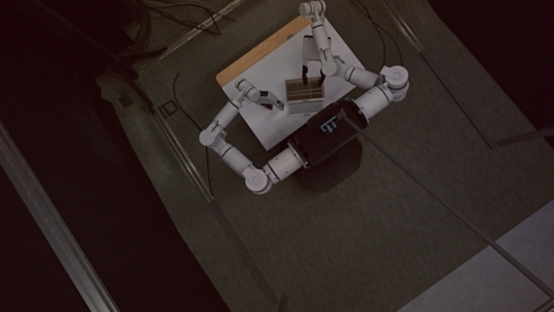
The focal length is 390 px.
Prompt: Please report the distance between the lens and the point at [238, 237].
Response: Maybe 2.97 m.

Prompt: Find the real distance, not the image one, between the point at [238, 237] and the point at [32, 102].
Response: Looks like 1.63 m.

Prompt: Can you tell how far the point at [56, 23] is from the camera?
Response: Roughly 2.09 m.

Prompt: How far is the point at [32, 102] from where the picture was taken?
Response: It's roughly 2.05 m from the lens.

